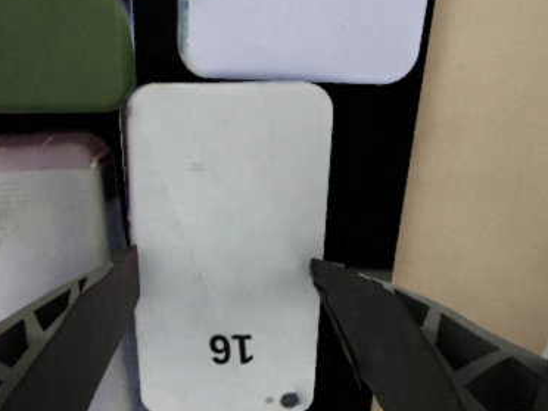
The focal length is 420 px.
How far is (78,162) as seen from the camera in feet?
0.37

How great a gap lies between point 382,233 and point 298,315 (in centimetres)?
3.9

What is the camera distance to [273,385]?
0.475 feet

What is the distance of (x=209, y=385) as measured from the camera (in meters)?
0.14

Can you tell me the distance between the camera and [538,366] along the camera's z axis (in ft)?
0.25

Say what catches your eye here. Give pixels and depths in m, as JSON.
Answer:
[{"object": "white phone", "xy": [234, 326], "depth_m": 0.135}]

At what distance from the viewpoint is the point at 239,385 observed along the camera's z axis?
14.3 centimetres

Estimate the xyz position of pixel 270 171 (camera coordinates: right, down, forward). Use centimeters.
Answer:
(-0.2, -1.0, 12.0)

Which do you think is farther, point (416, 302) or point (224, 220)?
point (224, 220)

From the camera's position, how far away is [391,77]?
0.12m

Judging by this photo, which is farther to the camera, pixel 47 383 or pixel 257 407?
pixel 257 407

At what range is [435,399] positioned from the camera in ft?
0.24

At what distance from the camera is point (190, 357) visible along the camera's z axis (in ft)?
0.45

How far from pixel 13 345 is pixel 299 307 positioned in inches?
3.23

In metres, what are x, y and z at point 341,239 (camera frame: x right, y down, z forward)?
(0.021, 0.011, 0.143)

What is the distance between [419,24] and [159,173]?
0.264ft

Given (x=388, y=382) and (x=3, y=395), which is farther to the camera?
(x=388, y=382)

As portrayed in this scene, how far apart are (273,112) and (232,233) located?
3.7 centimetres
